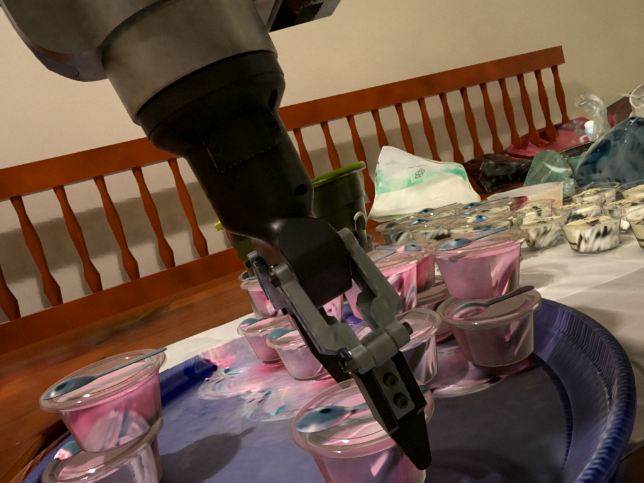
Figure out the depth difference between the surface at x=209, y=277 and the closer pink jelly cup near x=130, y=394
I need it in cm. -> Roughly 108.2 centimetres
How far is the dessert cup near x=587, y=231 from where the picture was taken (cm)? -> Roughly 52.1 centimetres
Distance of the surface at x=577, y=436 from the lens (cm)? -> Roughly 22.0 centimetres
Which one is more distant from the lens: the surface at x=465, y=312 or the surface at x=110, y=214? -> The surface at x=110, y=214
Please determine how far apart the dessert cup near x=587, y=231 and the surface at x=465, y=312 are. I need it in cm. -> Roughly 31.3 centimetres
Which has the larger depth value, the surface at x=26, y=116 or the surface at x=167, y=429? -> The surface at x=26, y=116
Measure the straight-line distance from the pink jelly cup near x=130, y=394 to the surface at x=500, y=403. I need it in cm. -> Roughly 24.5 centimetres
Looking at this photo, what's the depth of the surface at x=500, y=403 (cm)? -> Roughly 27.6 centimetres
